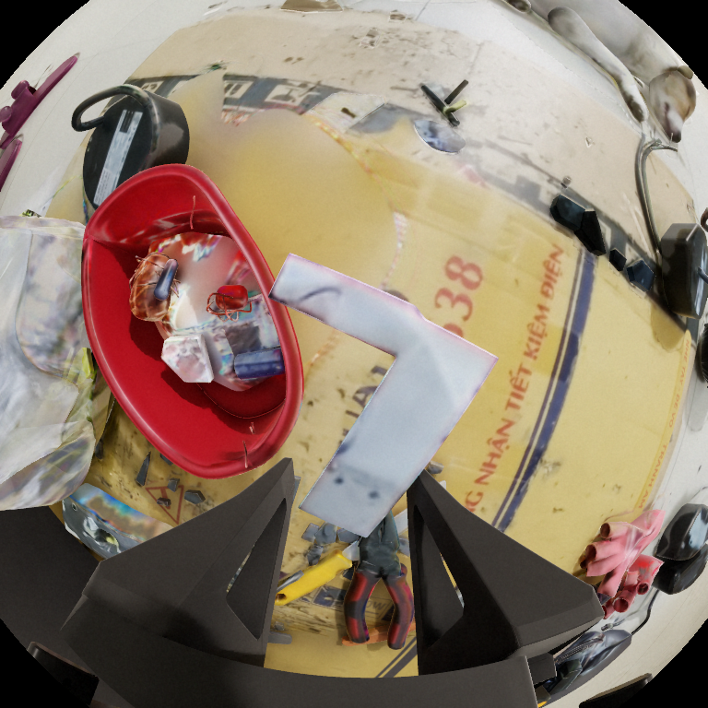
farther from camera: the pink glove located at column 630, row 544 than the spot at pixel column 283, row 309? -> yep
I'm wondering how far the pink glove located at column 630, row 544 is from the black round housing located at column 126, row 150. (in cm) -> 66.6cm
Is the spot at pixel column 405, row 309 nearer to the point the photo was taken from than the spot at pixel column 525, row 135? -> yep
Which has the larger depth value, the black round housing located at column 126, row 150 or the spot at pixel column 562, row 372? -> the spot at pixel column 562, row 372
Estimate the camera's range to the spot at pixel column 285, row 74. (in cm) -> 23.2cm
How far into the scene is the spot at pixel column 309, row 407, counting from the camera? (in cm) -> 23.6cm
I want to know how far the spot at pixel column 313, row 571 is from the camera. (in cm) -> 22.4cm
